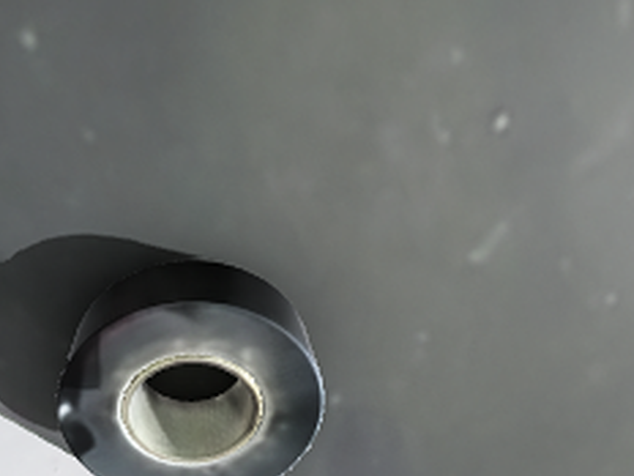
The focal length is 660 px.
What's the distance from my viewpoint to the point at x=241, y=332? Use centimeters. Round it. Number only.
15
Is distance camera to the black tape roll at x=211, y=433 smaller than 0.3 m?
Yes
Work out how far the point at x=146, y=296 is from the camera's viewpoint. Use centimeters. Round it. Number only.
15
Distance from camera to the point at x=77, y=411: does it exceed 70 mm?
Yes
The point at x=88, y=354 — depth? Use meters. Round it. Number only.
0.15
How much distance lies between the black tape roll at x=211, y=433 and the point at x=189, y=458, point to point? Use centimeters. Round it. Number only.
1
